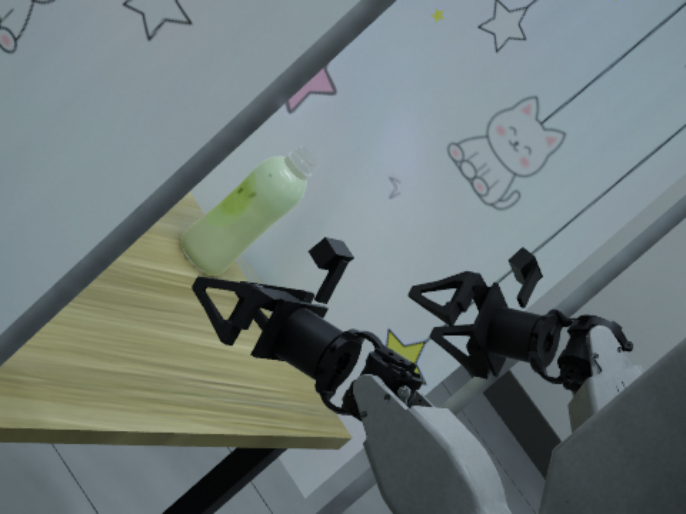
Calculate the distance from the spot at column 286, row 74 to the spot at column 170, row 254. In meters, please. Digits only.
1.1
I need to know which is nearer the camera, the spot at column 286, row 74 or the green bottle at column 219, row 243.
spot at column 286, row 74
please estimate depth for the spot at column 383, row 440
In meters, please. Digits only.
3.0
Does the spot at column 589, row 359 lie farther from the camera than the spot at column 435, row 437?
Yes.
